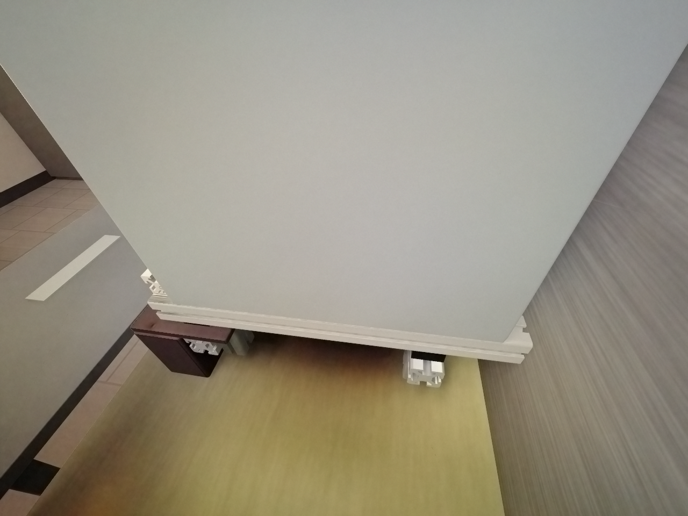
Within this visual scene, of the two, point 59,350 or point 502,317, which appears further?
point 59,350

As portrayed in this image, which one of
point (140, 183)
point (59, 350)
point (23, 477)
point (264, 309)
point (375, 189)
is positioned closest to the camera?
point (375, 189)

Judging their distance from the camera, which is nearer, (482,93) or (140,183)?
(482,93)

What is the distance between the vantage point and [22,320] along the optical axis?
0.557m

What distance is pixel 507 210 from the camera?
0.623 feet

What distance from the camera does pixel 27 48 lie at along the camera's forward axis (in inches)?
6.81

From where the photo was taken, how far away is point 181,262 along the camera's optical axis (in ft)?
0.948

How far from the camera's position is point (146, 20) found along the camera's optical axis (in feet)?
0.501

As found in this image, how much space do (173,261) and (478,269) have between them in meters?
0.286

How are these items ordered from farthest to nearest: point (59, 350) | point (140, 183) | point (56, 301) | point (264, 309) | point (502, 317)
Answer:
point (56, 301)
point (59, 350)
point (264, 309)
point (502, 317)
point (140, 183)

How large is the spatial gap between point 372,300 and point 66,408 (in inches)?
20.36

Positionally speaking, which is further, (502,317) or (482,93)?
(502,317)

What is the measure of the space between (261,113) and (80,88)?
0.121m

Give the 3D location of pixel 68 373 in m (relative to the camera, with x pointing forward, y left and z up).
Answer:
(0.470, 0.452, -0.189)

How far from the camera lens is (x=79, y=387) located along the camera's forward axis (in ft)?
1.499

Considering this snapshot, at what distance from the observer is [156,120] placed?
0.623 feet

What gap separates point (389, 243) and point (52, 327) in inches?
26.82

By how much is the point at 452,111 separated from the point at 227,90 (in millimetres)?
130

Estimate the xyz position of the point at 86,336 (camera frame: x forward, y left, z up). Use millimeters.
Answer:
(522, 468, -143)

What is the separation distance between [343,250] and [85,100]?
0.666 feet

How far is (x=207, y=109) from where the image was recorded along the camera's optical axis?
179 millimetres

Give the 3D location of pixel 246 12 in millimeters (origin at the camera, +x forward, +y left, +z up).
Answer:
(143, 49, 122)

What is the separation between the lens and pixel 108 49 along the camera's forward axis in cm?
16.6
